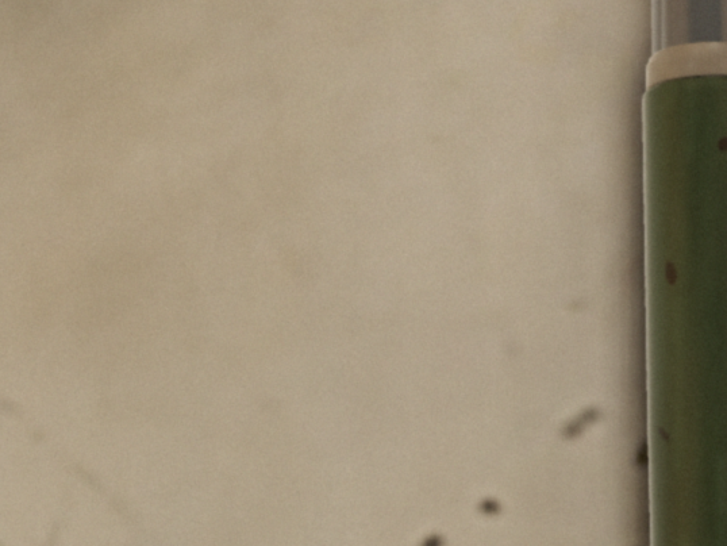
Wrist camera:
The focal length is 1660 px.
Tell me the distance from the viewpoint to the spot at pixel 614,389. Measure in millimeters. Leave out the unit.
155
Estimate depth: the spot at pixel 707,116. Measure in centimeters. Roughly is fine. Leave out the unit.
14
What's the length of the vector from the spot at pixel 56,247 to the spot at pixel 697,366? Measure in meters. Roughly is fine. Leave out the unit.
0.07
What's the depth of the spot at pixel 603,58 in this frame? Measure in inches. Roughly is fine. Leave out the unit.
6
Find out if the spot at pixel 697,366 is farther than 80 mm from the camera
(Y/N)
Y
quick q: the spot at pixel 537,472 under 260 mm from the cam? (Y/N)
Y
